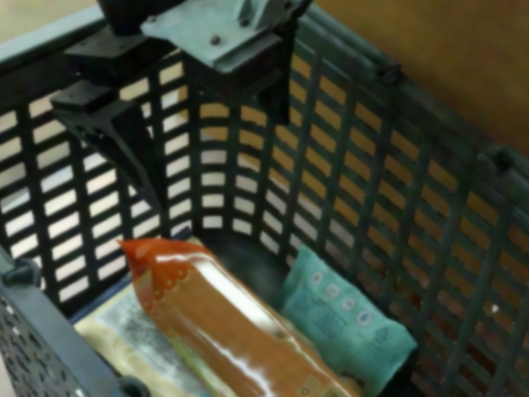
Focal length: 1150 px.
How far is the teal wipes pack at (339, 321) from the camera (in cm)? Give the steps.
Physical size ≈ 5.2 cm
Endpoints: (317, 348), (362, 294)
Size in pixels = √((362 − 317)² + (348 − 294)²) = 70 px
Depth = focal length × physical size / size in pixels = 1150 × 5.2 / 70 = 85.4 cm
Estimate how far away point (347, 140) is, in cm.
81.8
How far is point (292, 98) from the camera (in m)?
0.848
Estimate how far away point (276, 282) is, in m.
0.939
